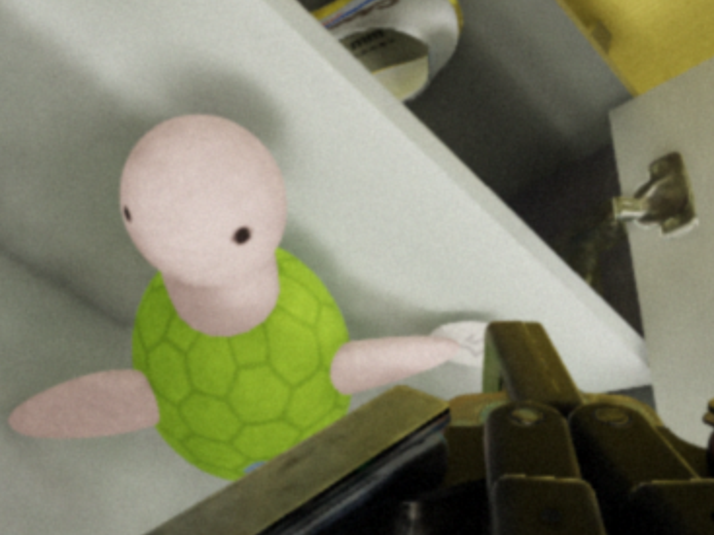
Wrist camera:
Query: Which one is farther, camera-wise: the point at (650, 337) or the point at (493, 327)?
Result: point at (650, 337)
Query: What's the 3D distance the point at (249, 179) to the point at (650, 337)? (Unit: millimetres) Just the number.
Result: 250
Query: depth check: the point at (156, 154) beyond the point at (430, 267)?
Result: No.
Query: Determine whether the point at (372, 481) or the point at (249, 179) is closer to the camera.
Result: point at (372, 481)
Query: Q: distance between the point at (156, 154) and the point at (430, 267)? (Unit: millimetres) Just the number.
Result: 168
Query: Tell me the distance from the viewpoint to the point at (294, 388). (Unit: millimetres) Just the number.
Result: 383
